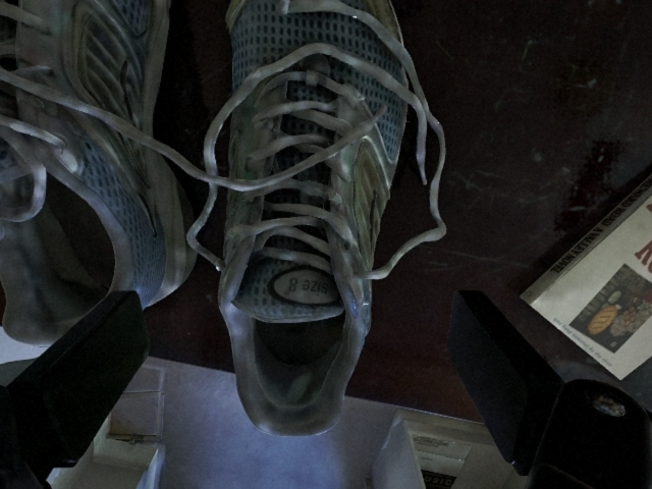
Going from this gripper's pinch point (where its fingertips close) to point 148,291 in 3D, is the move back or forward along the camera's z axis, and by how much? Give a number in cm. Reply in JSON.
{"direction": "forward", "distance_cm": 8.2}

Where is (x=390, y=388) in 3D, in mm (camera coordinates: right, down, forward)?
(55, 124, 304)

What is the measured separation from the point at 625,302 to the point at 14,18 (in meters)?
0.382

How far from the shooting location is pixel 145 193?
7.01 inches

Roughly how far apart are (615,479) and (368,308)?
0.410 ft

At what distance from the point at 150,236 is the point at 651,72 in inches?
12.56

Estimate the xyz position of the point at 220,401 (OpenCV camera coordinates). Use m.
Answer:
(-0.387, 0.576, 1.278)

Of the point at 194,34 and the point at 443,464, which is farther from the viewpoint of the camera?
the point at 443,464

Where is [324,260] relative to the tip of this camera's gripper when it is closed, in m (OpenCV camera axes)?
(0.007, -0.013, 0.039)

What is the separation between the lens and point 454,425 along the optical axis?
133.8cm

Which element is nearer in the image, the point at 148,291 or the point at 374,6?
the point at 374,6

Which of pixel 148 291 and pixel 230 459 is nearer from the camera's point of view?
pixel 148 291

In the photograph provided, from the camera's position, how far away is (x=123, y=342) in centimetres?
8.7

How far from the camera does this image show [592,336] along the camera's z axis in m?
0.271

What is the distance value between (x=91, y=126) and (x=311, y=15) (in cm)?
10.8

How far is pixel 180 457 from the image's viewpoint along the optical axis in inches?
53.77

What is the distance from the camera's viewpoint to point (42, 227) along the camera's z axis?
200 mm

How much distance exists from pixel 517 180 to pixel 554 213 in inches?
1.54

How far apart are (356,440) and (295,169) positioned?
1445mm

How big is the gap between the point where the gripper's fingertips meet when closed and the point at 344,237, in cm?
4.3

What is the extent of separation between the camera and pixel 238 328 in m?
0.179

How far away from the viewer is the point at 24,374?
0.209 ft

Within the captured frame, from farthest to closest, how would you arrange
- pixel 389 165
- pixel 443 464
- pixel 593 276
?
pixel 443 464, pixel 593 276, pixel 389 165

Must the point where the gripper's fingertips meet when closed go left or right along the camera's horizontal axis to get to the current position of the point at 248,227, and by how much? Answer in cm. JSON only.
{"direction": "left", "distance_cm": 2.4}

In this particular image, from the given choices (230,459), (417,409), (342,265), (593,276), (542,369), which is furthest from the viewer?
(230,459)

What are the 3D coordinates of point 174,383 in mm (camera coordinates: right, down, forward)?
(-542, 498, 1246)

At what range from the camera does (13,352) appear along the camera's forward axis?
28.85 inches
